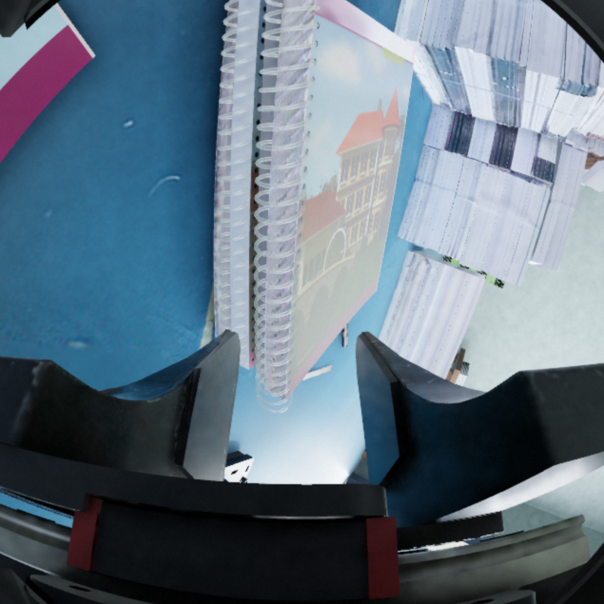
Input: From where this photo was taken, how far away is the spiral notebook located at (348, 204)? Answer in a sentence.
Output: I'd estimate 28.0 cm.
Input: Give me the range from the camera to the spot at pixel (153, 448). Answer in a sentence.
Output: The camera is 6.8 cm from the spot at pixel (153, 448).
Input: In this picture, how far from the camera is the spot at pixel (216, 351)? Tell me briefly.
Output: Roughly 11.3 cm.
